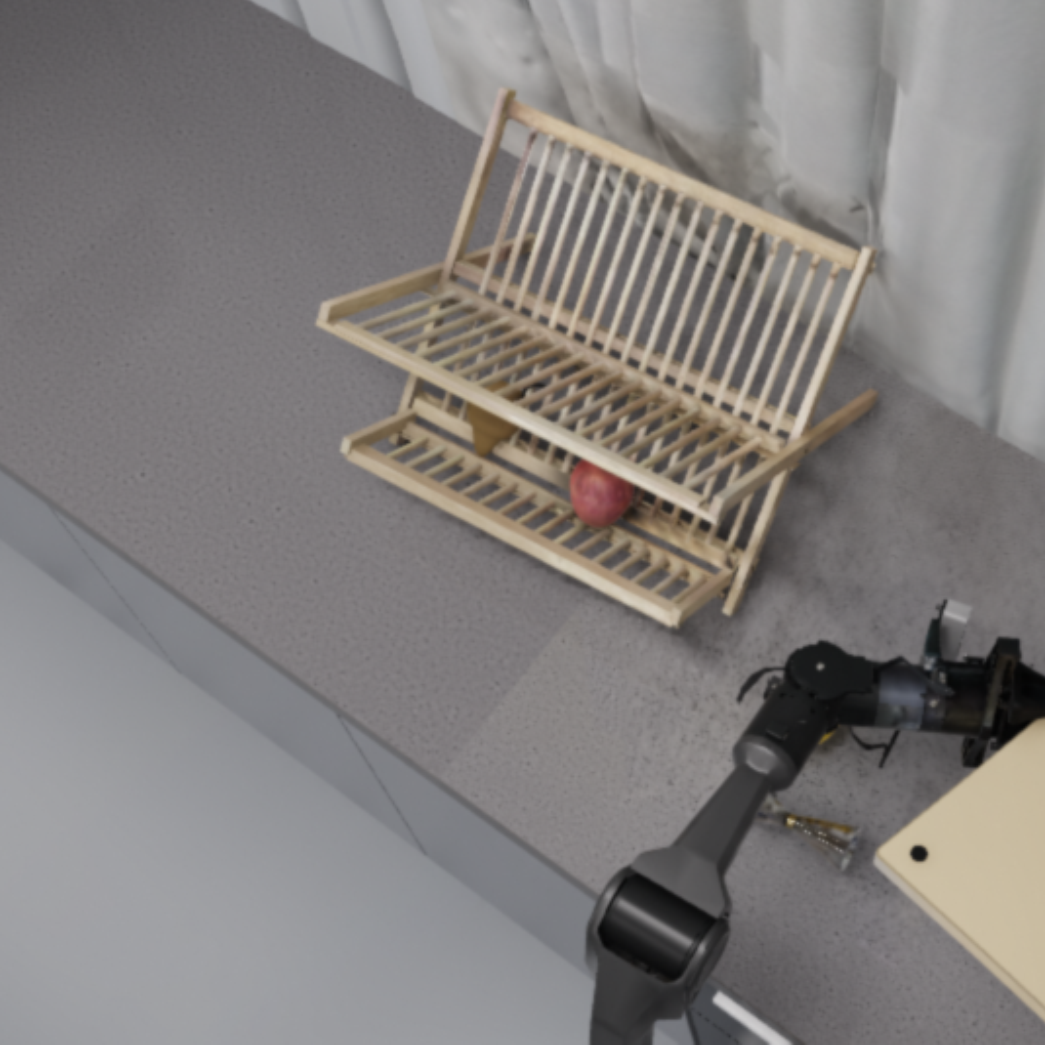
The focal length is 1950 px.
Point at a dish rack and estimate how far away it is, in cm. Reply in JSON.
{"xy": [694, 540], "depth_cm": 194.4}
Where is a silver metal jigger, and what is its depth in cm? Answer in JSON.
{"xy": [827, 844], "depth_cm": 180.3}
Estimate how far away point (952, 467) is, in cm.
202.0
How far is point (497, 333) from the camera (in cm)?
213.5
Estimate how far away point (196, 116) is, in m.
2.306
